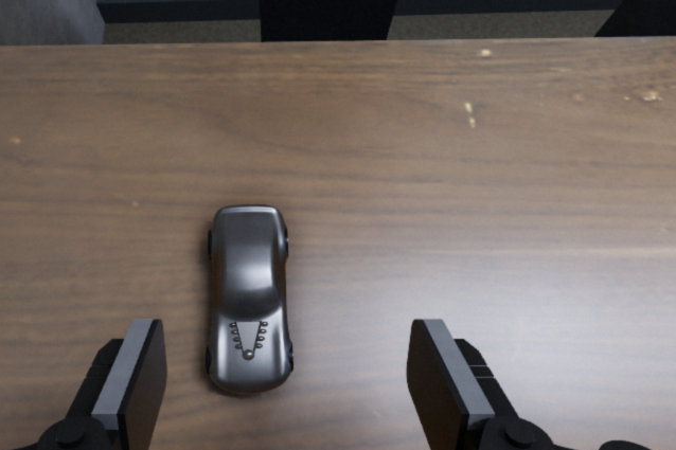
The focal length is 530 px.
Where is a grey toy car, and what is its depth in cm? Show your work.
Location: (250, 323)
Opposite edges: (249, 204), (249, 393)
Size in the image = 393 − 204 = 189 px
Physical size ≈ 7.3 cm
Distance from the camera = focal length × physical size / size in the image = 530 × 7.3 / 189 = 20.5 cm
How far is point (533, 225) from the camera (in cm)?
22.7
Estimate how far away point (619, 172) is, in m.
0.23
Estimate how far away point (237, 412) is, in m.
0.20
